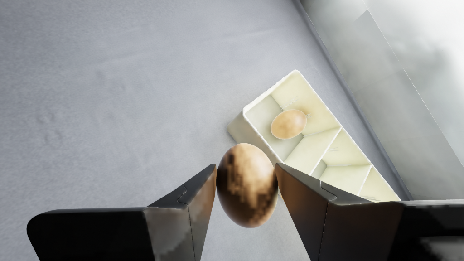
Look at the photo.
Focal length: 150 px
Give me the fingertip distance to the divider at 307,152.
14.4 centimeters.

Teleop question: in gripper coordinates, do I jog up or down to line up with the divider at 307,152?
Down.

